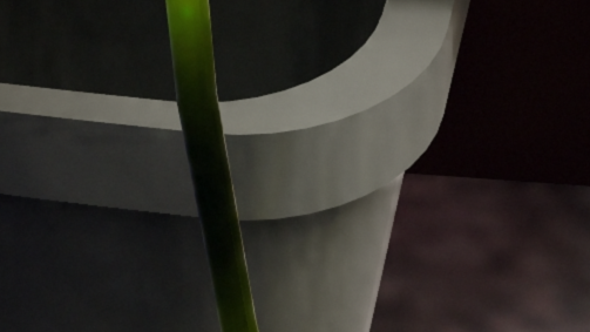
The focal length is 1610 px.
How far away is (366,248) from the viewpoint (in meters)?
0.680

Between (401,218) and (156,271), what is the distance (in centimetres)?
48.2

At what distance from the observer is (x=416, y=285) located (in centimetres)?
106.7

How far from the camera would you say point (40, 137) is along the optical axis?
60.1cm

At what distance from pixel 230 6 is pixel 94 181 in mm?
251

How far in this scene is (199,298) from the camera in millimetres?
660

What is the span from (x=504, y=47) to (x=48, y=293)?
48.0cm

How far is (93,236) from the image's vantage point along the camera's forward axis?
645 millimetres

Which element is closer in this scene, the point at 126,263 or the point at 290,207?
the point at 290,207

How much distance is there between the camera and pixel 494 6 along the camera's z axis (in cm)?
105.1

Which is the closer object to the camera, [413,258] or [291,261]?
[291,261]

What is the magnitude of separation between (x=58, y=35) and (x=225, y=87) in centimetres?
9.5

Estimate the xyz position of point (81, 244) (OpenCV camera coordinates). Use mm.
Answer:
(-86, 32, 650)

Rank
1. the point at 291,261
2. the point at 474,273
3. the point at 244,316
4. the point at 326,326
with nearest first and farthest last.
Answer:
the point at 244,316 → the point at 291,261 → the point at 326,326 → the point at 474,273

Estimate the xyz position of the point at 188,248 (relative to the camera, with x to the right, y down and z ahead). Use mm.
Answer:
(-42, 33, 639)

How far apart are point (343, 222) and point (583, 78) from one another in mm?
471

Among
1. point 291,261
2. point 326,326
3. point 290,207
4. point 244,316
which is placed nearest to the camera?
point 244,316

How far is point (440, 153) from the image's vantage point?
44.77 inches

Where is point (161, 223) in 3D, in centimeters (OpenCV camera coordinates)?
(-5.2, 2.3, 63.1)

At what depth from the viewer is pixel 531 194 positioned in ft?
3.718

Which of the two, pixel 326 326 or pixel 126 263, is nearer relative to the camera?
pixel 126 263

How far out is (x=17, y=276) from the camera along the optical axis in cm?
67.5
